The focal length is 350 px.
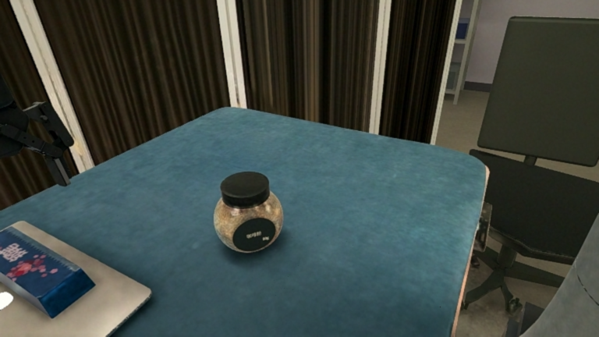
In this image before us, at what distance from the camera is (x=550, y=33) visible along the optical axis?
103.0 cm

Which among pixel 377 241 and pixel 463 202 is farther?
pixel 463 202

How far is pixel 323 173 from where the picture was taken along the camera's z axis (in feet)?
2.205

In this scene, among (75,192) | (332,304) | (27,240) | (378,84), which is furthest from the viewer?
(378,84)

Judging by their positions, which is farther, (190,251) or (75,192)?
(75,192)

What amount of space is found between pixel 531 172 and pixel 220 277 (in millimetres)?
1167

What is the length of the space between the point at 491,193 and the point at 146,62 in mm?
1190

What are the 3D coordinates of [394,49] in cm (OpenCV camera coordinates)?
(36.7, -46.1, 134.3)

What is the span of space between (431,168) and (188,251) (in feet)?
1.540

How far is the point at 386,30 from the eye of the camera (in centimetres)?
126.6

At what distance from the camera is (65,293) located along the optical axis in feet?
1.292

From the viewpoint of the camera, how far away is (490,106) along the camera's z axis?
1.197m

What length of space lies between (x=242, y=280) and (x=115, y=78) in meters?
0.979

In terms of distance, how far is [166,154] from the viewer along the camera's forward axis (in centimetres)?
75.8

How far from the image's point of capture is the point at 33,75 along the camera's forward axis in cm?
103.8

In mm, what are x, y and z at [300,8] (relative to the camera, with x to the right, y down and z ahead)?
(4, -549, 1194)

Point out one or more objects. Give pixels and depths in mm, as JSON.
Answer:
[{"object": "jar", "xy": [263, 228], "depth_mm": 466}, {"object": "blue box", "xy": [26, 277], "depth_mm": 395}]

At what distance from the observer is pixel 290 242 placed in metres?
0.505
